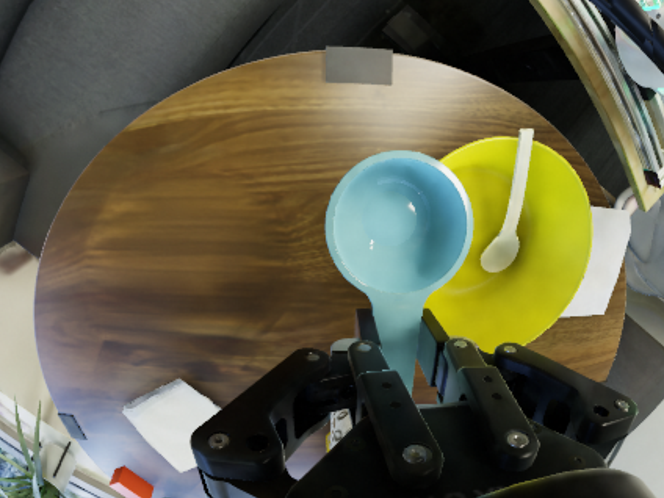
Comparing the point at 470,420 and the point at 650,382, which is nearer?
the point at 470,420

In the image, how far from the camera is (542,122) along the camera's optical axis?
0.871 feet

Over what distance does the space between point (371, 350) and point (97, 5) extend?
1118 mm

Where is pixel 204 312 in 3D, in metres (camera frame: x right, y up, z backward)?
(-0.115, -0.055, -0.308)

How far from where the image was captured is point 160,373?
33.0 cm

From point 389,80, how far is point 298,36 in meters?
1.077

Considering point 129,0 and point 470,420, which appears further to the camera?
point 129,0

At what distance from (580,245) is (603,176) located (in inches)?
64.19

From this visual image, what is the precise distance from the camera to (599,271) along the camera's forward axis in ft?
1.056

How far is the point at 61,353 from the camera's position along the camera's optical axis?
0.313 meters

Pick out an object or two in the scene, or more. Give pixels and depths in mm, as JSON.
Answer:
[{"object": "red block", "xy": [129, 486], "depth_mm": 368}, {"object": "spoon", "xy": [505, 249], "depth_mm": 295}, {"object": "light blue measuring cup", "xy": [395, 263], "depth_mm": 177}, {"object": "green plant", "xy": [52, 475], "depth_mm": 525}]

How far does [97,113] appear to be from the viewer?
2.622 feet

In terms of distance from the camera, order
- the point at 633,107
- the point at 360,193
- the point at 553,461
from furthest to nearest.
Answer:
the point at 633,107
the point at 360,193
the point at 553,461

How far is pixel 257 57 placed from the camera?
112.7cm

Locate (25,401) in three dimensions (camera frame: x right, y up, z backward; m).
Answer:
(-0.760, -0.345, -0.604)

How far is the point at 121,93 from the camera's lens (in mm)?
792

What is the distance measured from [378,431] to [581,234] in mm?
257

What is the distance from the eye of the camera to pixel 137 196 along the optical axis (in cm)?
26.5
